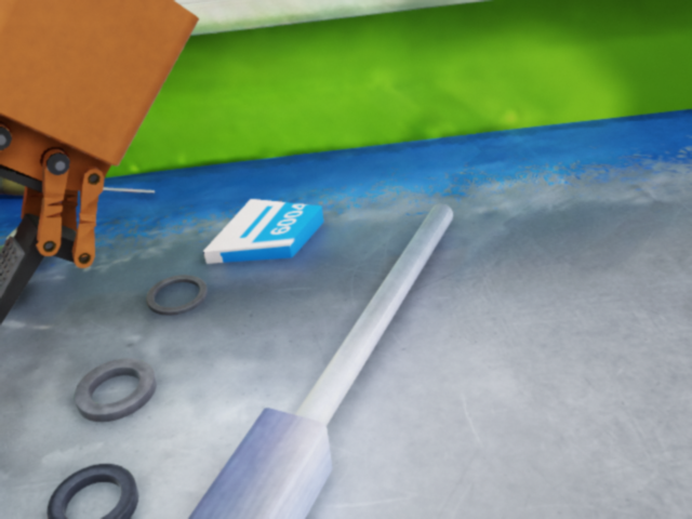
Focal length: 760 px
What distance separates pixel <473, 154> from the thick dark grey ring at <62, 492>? about 406mm
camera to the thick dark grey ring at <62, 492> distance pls about 359mm
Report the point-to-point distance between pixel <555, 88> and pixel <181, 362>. about 392mm
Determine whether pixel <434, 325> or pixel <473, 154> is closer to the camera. pixel <434, 325>
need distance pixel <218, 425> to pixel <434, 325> about 138mm
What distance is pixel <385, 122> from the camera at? about 638mm
